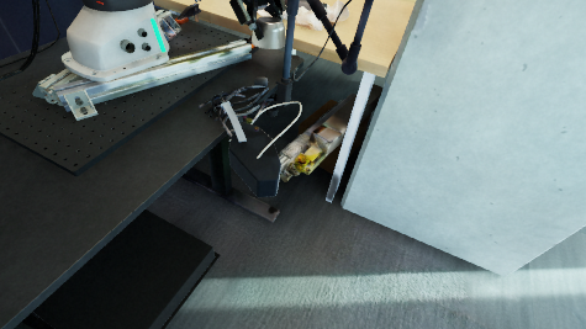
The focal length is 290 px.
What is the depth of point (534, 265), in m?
1.338
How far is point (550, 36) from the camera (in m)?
0.702
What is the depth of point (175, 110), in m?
0.662
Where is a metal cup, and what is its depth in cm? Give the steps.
Pixel: (273, 37)
Endpoints: (267, 16), (267, 48)
Size in pixels = 48 - 16 = 32 px
Real size ~ 7.7 cm
Distance from the camera = focal length * real size / size in pixels = 290 * 7.7 / 32 = 69.8 cm
